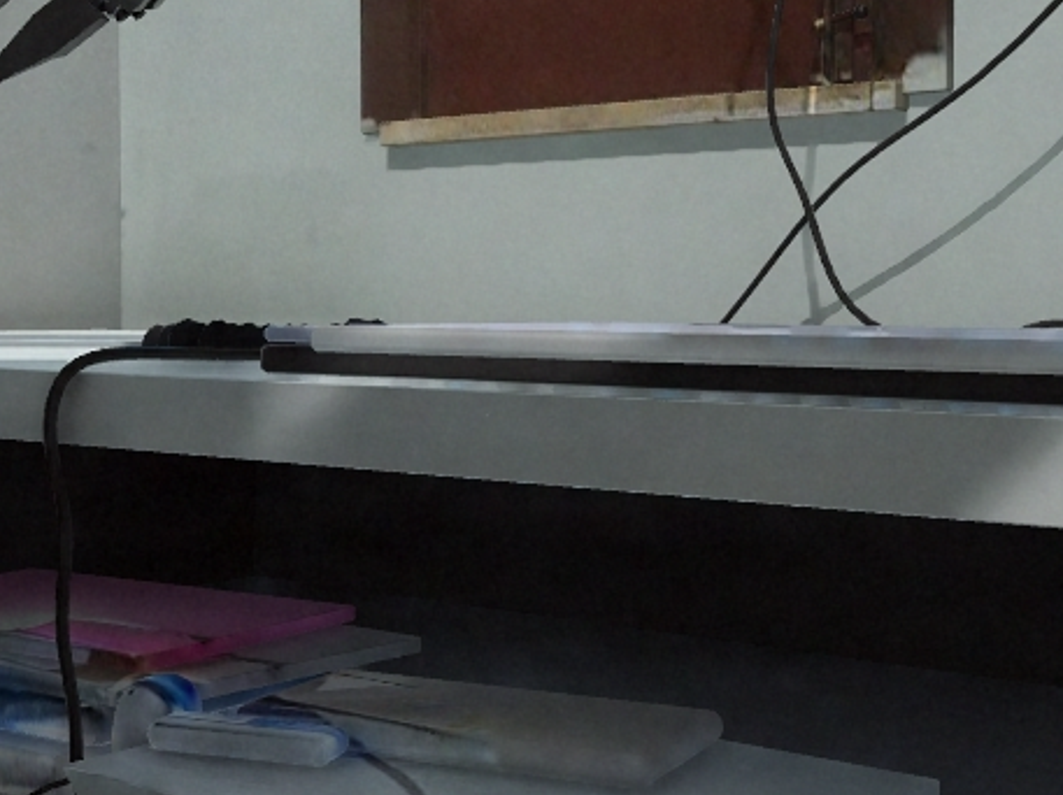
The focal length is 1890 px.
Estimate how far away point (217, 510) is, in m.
1.52
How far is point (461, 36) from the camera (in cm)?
147.1
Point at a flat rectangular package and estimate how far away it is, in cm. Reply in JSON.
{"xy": [580, 724], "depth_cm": 76.7}
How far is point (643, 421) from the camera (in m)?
0.61
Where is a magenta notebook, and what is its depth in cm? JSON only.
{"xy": [182, 633], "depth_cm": 92.7}
